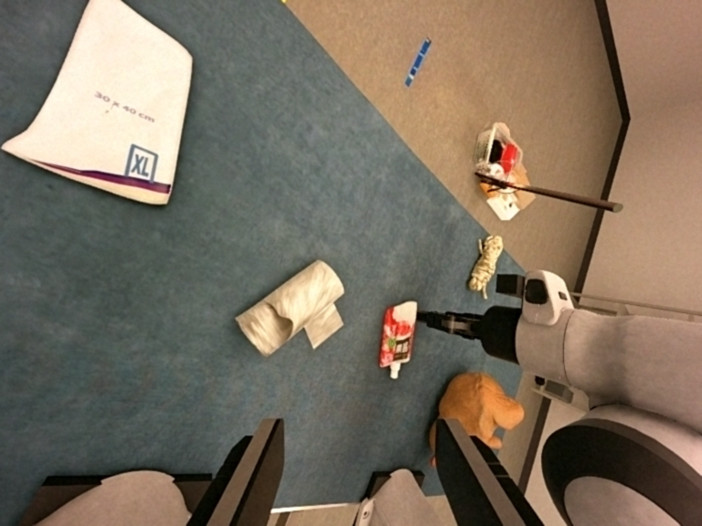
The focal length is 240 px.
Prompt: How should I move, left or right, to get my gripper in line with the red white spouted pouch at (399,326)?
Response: Right

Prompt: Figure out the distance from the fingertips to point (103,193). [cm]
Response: 35.2 cm

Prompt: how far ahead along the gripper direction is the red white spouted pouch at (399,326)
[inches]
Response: 15.7 in

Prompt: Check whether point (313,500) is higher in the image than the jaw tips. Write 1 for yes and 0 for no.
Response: 0

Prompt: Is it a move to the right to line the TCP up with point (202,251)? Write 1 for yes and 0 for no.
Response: 0

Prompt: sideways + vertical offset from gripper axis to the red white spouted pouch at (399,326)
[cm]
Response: Right: 9.7 cm, then down: 9.4 cm

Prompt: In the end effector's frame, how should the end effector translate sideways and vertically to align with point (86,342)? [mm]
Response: Left: 295 mm, then down: 34 mm

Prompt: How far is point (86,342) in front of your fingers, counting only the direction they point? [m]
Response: 0.174 m

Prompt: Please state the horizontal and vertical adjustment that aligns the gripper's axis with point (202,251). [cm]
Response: Left: 19.7 cm, then up: 6.5 cm

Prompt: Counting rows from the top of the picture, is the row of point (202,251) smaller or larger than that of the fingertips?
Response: Smaller

